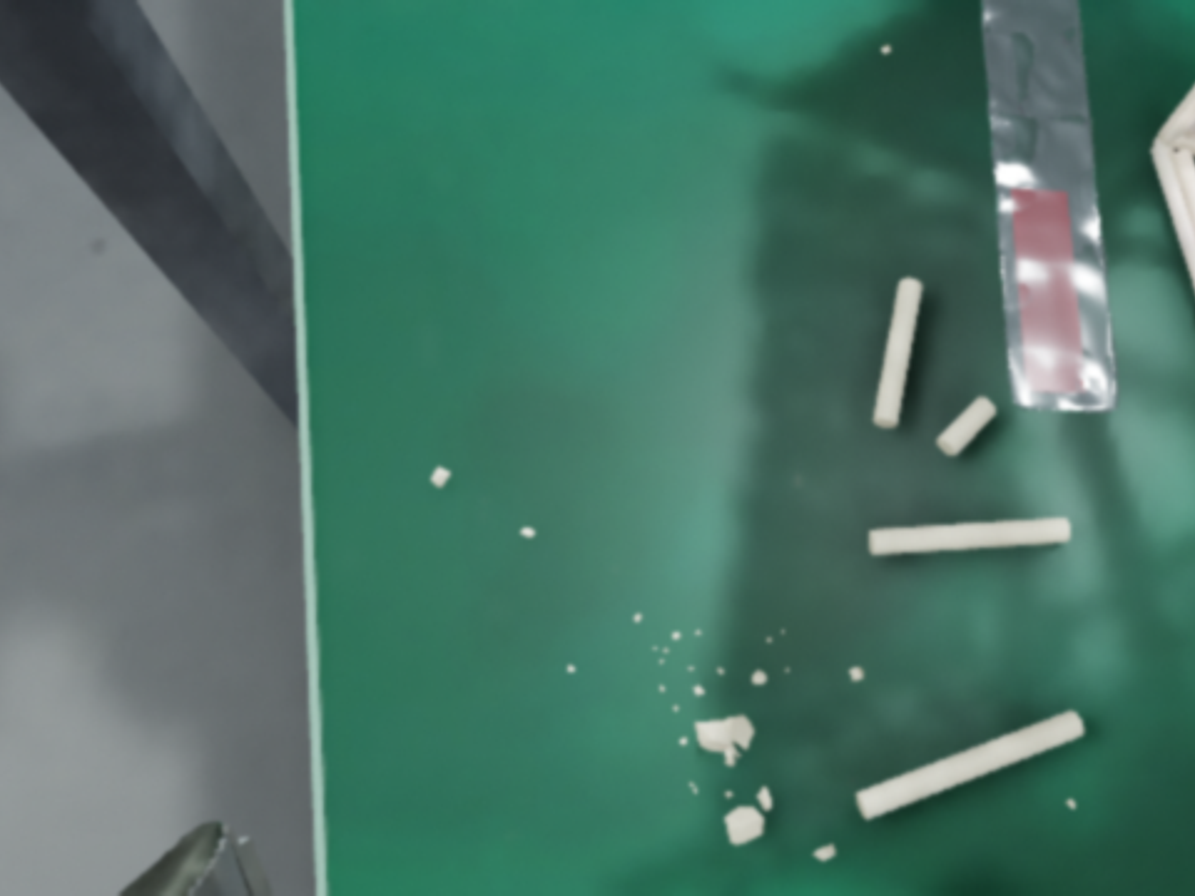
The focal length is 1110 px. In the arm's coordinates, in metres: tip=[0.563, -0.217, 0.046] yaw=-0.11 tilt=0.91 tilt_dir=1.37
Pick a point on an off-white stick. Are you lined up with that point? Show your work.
Off-white stick: at (887, 790)
Going straight down, the gripper lands at: (699, 837)
Error right in the image ≈ 0.031 m
Error up in the image ≈ 0.007 m
Image right, in the arm's axes = (cos(yaw), sin(yaw)) = (cos(-0.11), sin(-0.11)) = (0.994, -0.110)
Image up, in the arm's axes = (-sin(yaw), cos(yaw)) = (0.110, 0.994)
Move = error right × image right + error up × image up = 0.031 × (0.994, -0.110) + 0.007 × (0.110, 0.994) = (0.032, 0.004) m
Goal = tip + move = (0.563, -0.217) + (0.032, 0.004) = (0.595, -0.213) m
Distance to move = √(0.032² + 0.004²) = 0.032 m
Lined up (within 0.02 m)? 0.032 ≥ 0.02, so no
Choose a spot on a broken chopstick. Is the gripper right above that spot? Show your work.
Broken chopstick: at (892, 379)
Going straight down, the gripper lands at: (699, 837)
Error right in the image ≈ 0.035 m
Error up in the image ≈ 0.081 m
Image right, in the arm's axes = (cos(yaw), sin(yaw)) = (cos(-0.11), sin(-0.11)) = (0.994, -0.110)
Image up, in the arm's axes = (-sin(yaw), cos(yaw)) = (0.110, 0.994)
Move = error right × image right + error up × image up = 0.035 × (0.994, -0.110) + 0.081 × (0.110, 0.994) = (0.044, 0.077) m
Goal = tip + move = (0.563, -0.217) + (0.044, 0.077) = (0.607, -0.140) m
Distance to move = √(0.044² + 0.077²) = 0.089 m
Lined up (within 0.02 m)? 0.089 ≥ 0.02, so no
